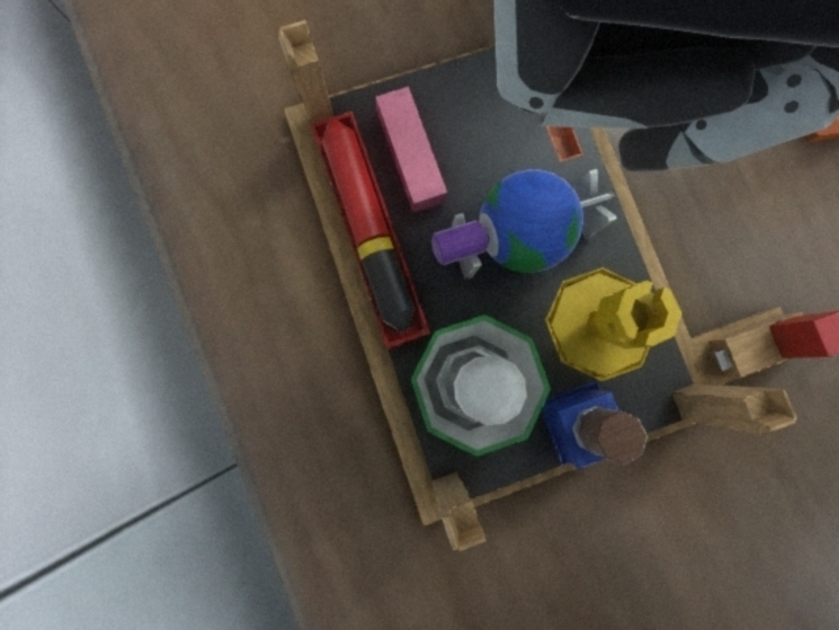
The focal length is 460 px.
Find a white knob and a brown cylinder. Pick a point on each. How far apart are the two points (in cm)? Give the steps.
White knob: at (488, 389), depth ≈ 18.8 cm
Brown cylinder: at (612, 436), depth ≈ 19.0 cm
Gap across the image ≈ 5.5 cm
Depth gap = 19.0 - 18.8 = 0.2 cm
Straight-line distance = sqrt(gap across the image^2 + depth gap^2) = sqrt(5.5^2 + 0.2^2) = 5.5 cm
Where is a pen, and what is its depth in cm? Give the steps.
Position in the image: (367, 214)
Edges: (337, 186), (368, 175)
Span in pixels = sqrt((368 - 337)^2 + (186 - 175)^2) = 33 px
Physical span ≈ 1.6 cm
Depth = focal length * physical span / span in pixels = 460 * 1.6 / 33 = 22.3 cm
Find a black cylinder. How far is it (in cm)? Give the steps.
Position in the image: (384, 278)
Edges: (372, 240), (404, 331)
Span in pixels = sqrt((404 - 372)^2 + (331 - 240)^2) = 96 px
Physical span ≈ 4.6 cm
Depth = focal length * physical span / span in pixels = 460 * 4.6 / 96 = 22.0 cm
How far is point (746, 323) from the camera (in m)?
0.252
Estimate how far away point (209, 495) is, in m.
0.345
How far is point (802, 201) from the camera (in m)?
0.269
